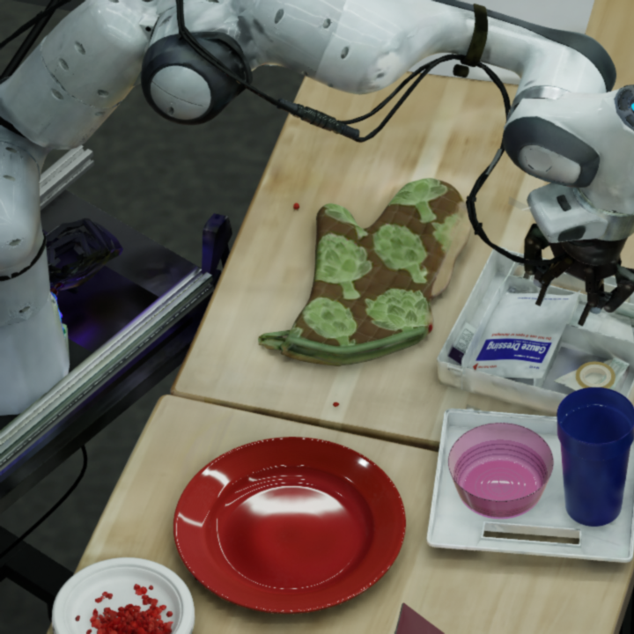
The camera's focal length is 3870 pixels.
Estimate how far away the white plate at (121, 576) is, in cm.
421.4
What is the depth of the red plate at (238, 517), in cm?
432.0
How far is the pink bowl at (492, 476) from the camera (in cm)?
435.8
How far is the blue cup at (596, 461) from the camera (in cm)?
453.8
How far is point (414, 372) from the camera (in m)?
4.53
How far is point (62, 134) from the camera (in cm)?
429.2
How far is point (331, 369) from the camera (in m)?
4.53
